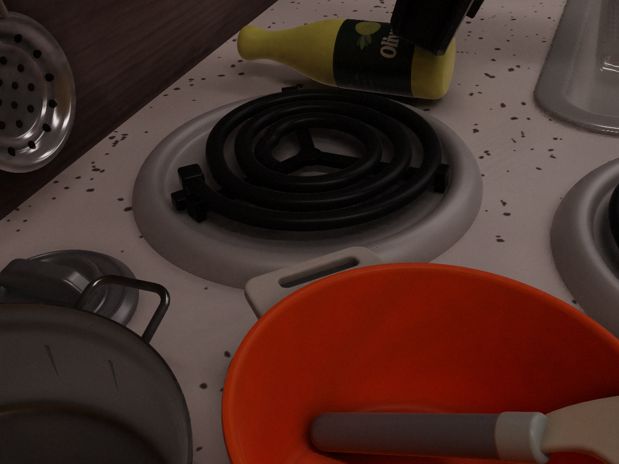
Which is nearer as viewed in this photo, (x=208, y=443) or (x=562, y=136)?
(x=208, y=443)

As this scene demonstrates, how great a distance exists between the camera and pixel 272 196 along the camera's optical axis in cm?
26.0

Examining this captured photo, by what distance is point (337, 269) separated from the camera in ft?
0.587

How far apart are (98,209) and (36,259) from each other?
0.045 metres

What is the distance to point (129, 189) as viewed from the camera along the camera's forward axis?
0.294 m

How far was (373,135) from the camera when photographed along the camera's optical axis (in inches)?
11.51

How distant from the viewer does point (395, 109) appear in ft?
1.020

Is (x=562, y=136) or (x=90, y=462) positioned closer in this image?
(x=90, y=462)

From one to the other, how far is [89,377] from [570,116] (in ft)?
0.789

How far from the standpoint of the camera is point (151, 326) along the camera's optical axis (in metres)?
0.174

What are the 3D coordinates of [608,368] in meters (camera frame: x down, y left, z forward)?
(0.029, -0.062, 0.150)

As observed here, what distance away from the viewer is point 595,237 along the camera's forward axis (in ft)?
0.814

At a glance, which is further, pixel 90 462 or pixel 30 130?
pixel 30 130

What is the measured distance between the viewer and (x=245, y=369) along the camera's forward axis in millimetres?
143

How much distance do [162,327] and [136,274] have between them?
0.030 meters

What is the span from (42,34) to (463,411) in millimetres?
200

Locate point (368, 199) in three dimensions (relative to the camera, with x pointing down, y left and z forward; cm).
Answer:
(-1.2, -2.2, 26.3)

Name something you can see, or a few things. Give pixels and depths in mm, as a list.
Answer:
- beige utensil (532, 447): 137 mm
- yellow bottle (386, 59): 327 mm
